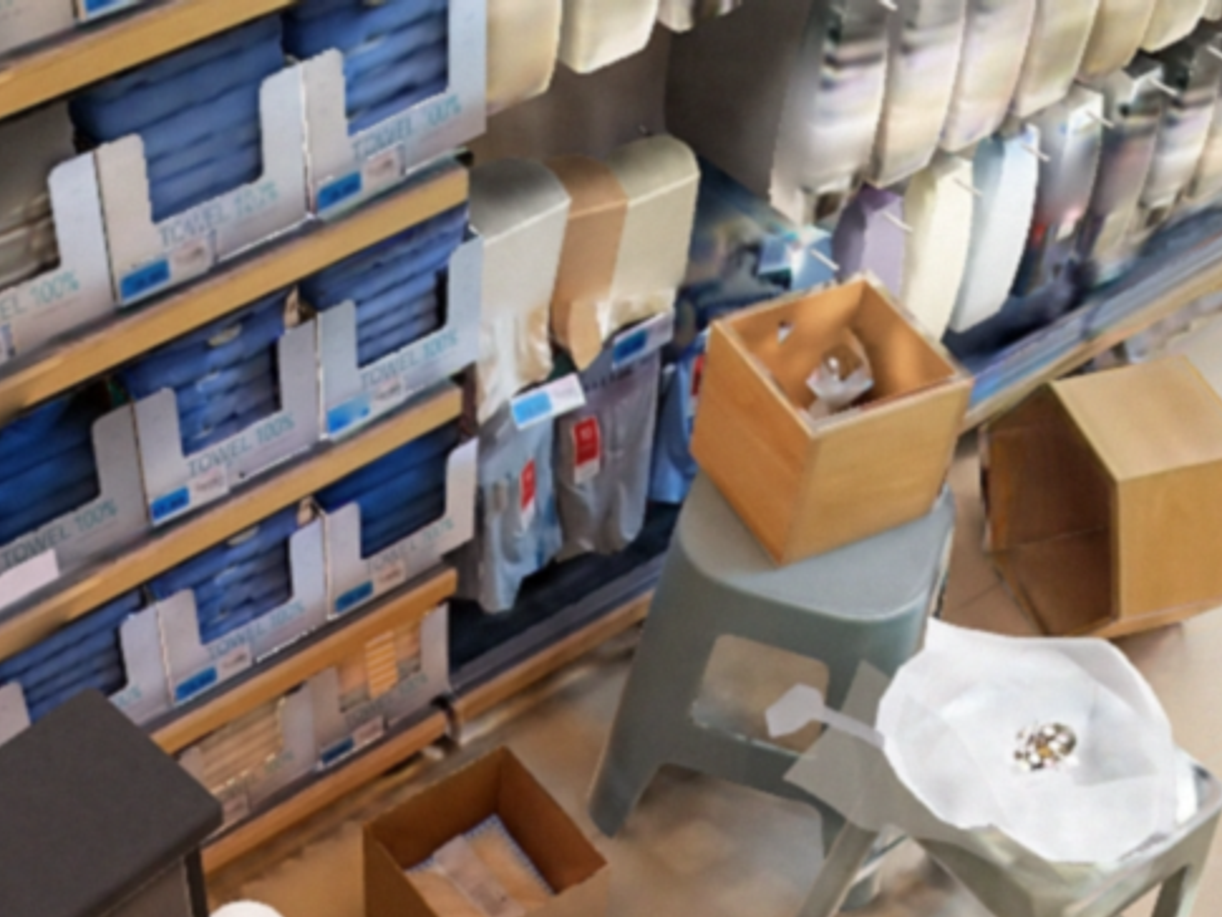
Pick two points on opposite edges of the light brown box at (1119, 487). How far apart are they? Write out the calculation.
Real size ≈ 34.1 cm
Opposite edges: (1097, 373), (1148, 629)
Apparent size = sqrt((1148 - 1097)^2 + (629 - 373)^2) = 261 px
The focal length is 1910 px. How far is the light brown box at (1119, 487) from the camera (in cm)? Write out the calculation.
Depth = focal length * real size / apparent size = 1910 * 34.1 / 261 = 249.5 cm
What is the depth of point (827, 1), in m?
2.095
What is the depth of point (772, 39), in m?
2.174
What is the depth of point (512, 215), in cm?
202.6
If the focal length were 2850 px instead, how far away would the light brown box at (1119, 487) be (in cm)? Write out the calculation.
Depth = focal length * real size / apparent size = 2850 * 34.1 / 261 = 372.4 cm
